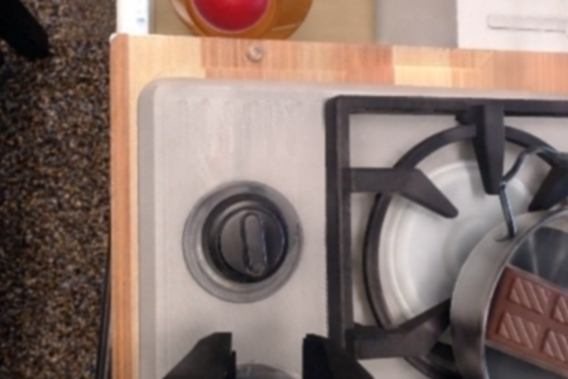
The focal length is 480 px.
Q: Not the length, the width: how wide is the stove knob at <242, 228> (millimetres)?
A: roughly 35 millimeters
